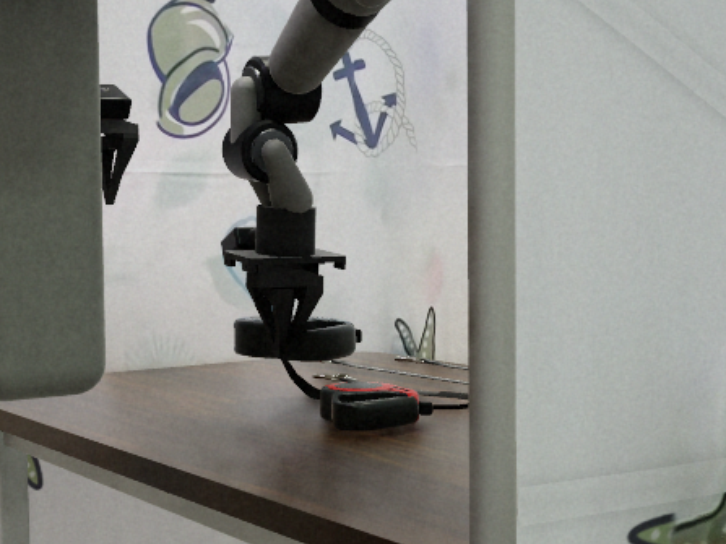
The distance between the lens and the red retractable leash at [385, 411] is 119.0 centimeters.
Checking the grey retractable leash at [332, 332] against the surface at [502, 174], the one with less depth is the surface at [502, 174].
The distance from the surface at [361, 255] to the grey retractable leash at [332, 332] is 61.3 centimeters.
